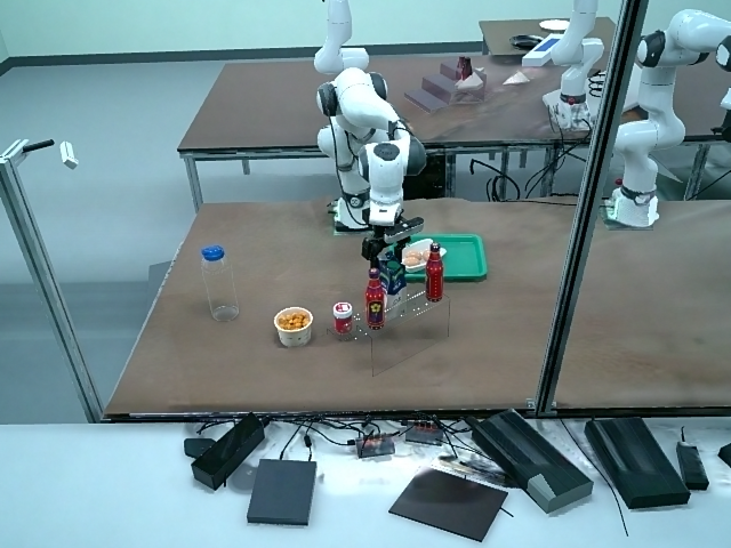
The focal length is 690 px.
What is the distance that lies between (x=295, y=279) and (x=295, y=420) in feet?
2.151

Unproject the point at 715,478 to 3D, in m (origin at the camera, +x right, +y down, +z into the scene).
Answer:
(0.837, 0.490, 1.652)

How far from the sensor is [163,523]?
161.0 cm

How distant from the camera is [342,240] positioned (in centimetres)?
257.8

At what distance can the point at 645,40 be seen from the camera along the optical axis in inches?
85.55

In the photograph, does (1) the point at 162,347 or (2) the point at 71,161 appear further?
(1) the point at 162,347

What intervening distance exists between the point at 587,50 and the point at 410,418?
6.997 ft

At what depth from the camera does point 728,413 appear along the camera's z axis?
1820 millimetres

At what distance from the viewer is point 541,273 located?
2355mm

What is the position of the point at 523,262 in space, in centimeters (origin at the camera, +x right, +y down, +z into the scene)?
(55.3, -4.2, 241.5)

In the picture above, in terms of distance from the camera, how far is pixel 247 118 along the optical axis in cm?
358.3

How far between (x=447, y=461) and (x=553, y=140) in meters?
1.987

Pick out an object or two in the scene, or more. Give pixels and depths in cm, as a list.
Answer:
- clear bottle (215, 280): 210.7 cm
- clear display stand (387, 345): 194.3 cm
- big adapter (213, 469): 166.5 cm

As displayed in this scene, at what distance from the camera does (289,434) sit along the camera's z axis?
181.8cm

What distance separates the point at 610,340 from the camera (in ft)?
6.760

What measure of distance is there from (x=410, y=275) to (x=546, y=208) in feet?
2.387

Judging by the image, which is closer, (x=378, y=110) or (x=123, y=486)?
(x=123, y=486)

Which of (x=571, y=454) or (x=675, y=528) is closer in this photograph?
(x=675, y=528)
